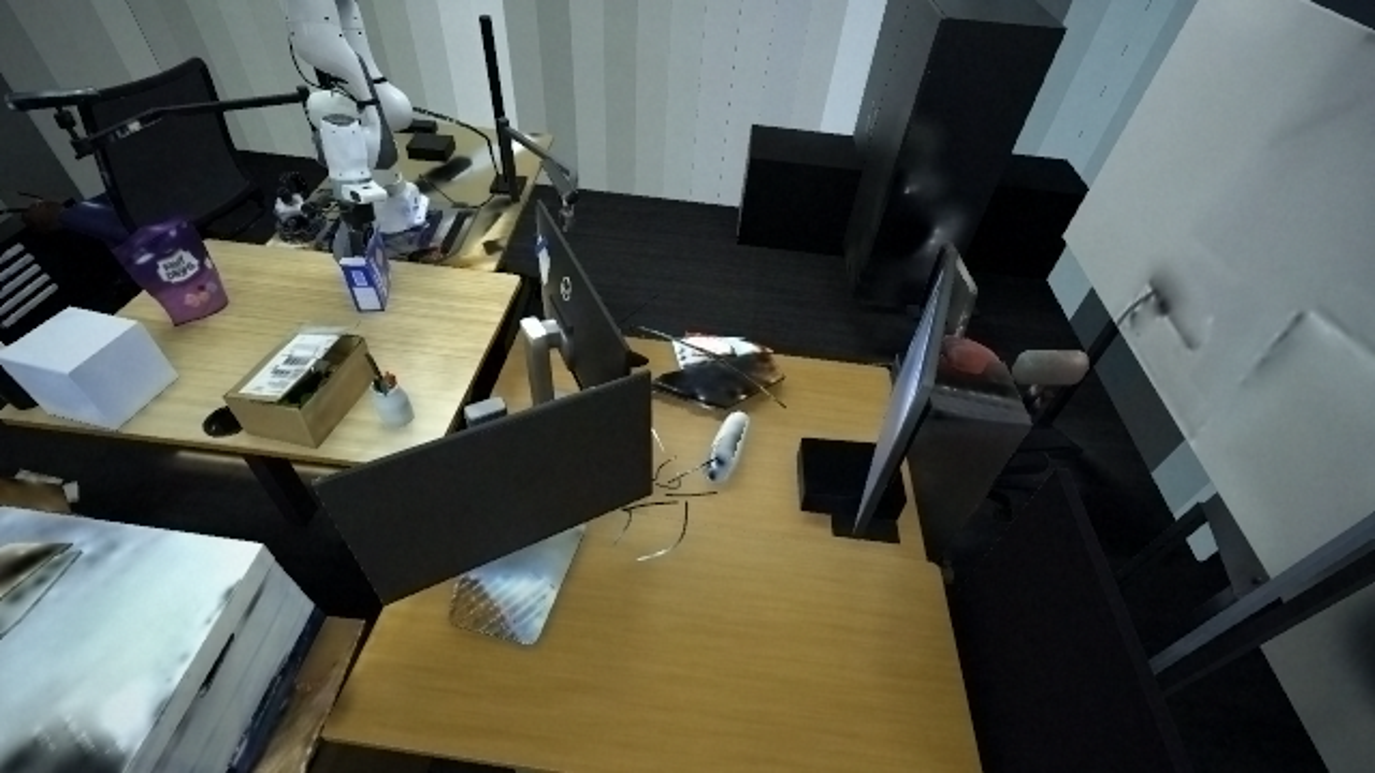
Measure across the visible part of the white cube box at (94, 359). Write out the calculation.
Real span ≈ 25.6 cm
Opposite edges: (40, 406), (139, 322)
Span in pixels = √((139 - 40)² + (406 - 322)²) = 130 px
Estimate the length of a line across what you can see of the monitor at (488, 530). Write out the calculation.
Real span ≈ 52.7 cm
Opposite edges: (374, 586), (653, 452)
Span in pixels = √((653 - 374)² + (586 - 452)²) = 310 px
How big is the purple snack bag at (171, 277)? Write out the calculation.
Real span ≈ 23.4 cm
Opposite edges: (150, 225), (190, 321)
Span in pixels = √((190 - 150)² + (321 - 225)²) = 104 px
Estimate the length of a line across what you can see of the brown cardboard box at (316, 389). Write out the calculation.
Real span ≈ 19.8 cm
Opposite edges: (275, 347), (343, 416)
Span in pixels = √((343 - 275)² + (416 - 347)²) = 97 px
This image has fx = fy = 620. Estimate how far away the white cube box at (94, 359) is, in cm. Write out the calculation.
Depth = focal length · real span / span in pixels = 620 · 25.6 / 130 = 122.1 cm
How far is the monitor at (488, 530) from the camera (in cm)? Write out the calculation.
Depth = focal length · real span / span in pixels = 620 · 52.7 / 310 = 105.4 cm
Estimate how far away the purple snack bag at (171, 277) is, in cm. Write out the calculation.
Depth = focal length · real span / span in pixels = 620 · 23.4 / 104 = 139.5 cm
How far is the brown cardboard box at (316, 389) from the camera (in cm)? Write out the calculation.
Depth = focal length · real span / span in pixels = 620 · 19.8 / 97 = 126.6 cm
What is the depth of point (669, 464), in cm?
148.6
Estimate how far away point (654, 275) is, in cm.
325.1
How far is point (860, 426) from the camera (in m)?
1.620
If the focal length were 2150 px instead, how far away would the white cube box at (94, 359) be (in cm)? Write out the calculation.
Depth = focal length · real span / span in pixels = 2150 · 25.6 / 130 = 423.4 cm
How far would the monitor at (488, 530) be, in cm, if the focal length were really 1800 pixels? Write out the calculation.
Depth = focal length · real span / span in pixels = 1800 · 52.7 / 310 = 306.0 cm
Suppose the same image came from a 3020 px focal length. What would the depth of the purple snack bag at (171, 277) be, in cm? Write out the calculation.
Depth = focal length · real span / span in pixels = 3020 · 23.4 / 104 = 679.5 cm
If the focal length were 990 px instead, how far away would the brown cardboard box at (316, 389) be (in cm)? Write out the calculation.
Depth = focal length · real span / span in pixels = 990 · 19.8 / 97 = 202.1 cm
